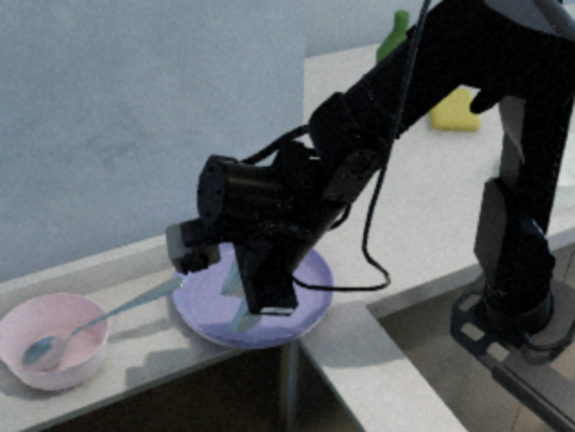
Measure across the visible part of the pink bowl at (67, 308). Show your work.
True span ≈ 11.8 cm
Edge pixels: (21, 303), (92, 374)
Apparent span = √((92 - 21)² + (374 - 303)²) = 100 px
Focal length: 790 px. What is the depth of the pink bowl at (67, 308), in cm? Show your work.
Depth = focal length × true span / apparent span = 790 × 11.8 / 100 = 93.2 cm
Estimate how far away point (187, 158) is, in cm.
94.9
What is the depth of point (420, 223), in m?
1.143
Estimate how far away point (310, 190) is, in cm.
68.2
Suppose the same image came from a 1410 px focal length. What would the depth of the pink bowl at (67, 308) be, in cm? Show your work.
Depth = focal length × true span / apparent span = 1410 × 11.8 / 100 = 166.4 cm
